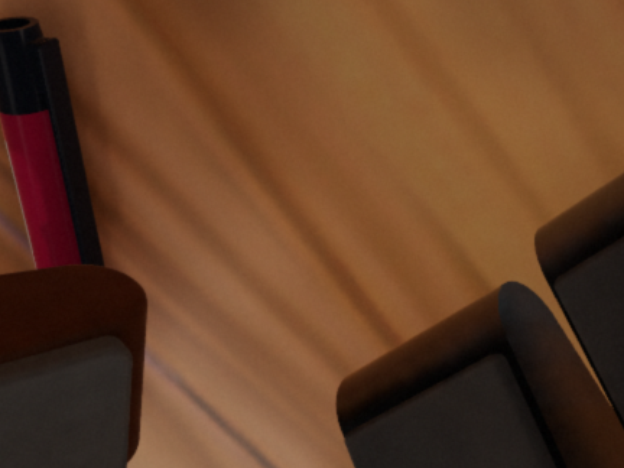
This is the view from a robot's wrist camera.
**Question:** Tell me which of the point at (x=35, y=292) and the pink pen barrel seen at (x=10, y=68) is more distant from the lens. Tell me briefly.
**Answer:** The pink pen barrel seen at (x=10, y=68) is farther.

**Question:** how far away is the point at (x=525, y=458) from the camera in this shot
Tell me briefly.
**Answer:** About 10.4 cm from the camera.

**Question:** Estimate the distance that separates the pink pen barrel seen at (x=10, y=68) and the point at (x=110, y=377). Tell me briefly.
**Answer:** 5.9 cm or so.

**Question:** From where this photo was taken, how far away is the point at (x=85, y=363)? Tell me briefly.
**Answer:** Around 11.0 cm.

**Question:** What's the straight distance from the point at (x=91, y=364) over to the point at (x=35, y=292)? Tell me briefly.
**Answer:** Roughly 1.4 cm.

**Question:** What's the distance to the point at (x=91, y=364) from the camera position? Tell me briefly.
**Answer:** About 11.0 cm.

